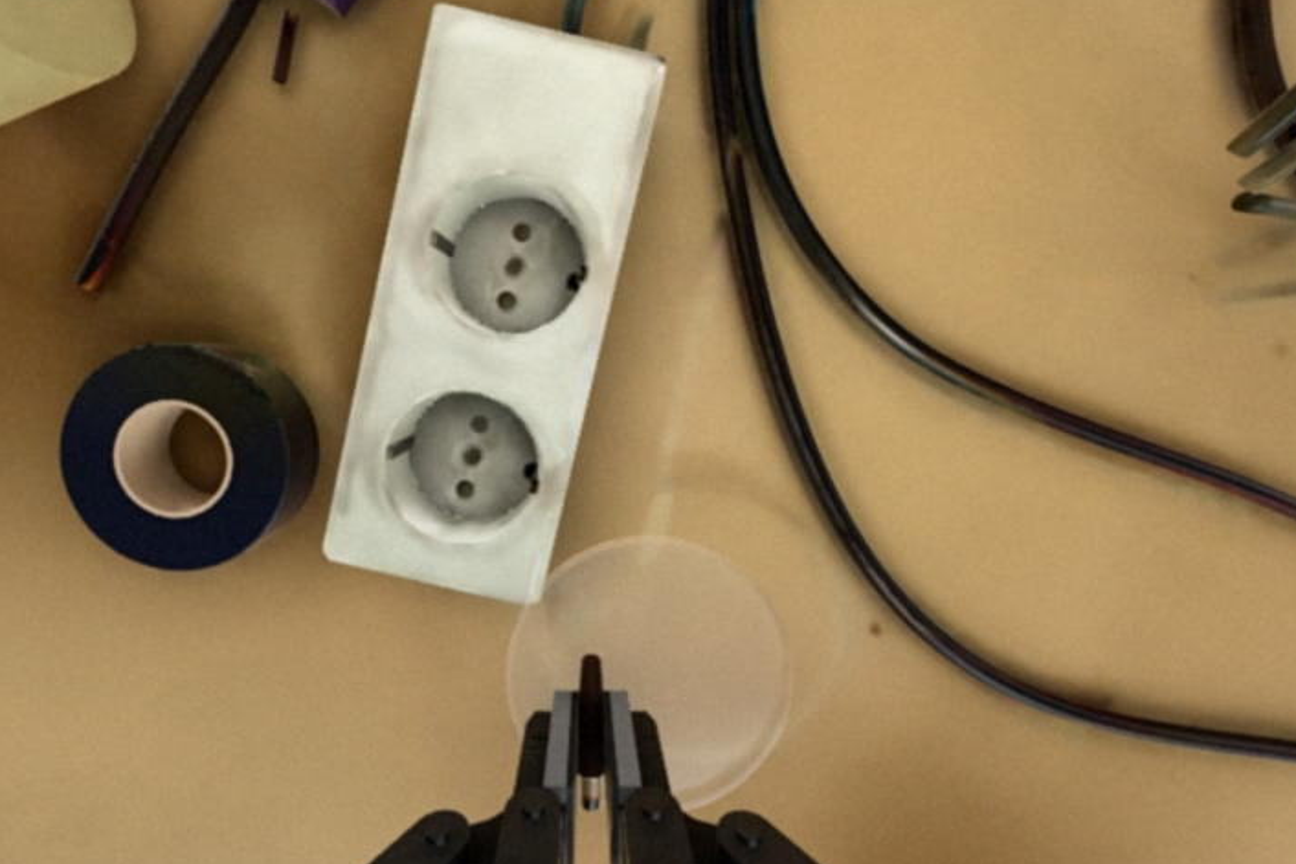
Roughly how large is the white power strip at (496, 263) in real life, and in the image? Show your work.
Real span ≈ 13.9 cm
Opposite edges: (422, 581), (552, 29)
Span in pixels = √((552 - 422)² + (581 - 29)²) = 567 px
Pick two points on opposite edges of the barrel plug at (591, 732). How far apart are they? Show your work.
Real span ≈ 4.4 cm
Opposite edges: (591, 655), (591, 810)
Span in pixels = 810 - 655 = 155 px
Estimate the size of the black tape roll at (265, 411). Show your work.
Real span ≈ 6.8 cm
Opposite edges: (189, 343), (189, 570)
Span in pixels = 570 - 343 = 227 px
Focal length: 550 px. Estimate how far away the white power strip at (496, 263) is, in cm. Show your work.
Depth = focal length · real span / span in pixels = 550 · 13.9 / 567 = 13.5 cm
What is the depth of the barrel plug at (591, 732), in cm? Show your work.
Depth = focal length · real span / span in pixels = 550 · 4.4 / 155 = 15.6 cm
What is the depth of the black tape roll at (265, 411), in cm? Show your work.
Depth = focal length · real span / span in pixels = 550 · 6.8 / 227 = 16.5 cm
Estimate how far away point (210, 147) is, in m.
0.173
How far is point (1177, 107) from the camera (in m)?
0.170
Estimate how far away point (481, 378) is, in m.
0.135
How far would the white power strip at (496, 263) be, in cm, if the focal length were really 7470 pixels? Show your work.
Depth = focal length · real span / span in pixels = 7470 · 13.9 / 567 = 183.1 cm
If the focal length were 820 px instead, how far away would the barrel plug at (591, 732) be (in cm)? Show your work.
Depth = focal length · real span / span in pixels = 820 · 4.4 / 155 = 23.3 cm
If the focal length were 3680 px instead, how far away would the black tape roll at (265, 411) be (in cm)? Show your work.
Depth = focal length · real span / span in pixels = 3680 · 6.8 / 227 = 110.2 cm
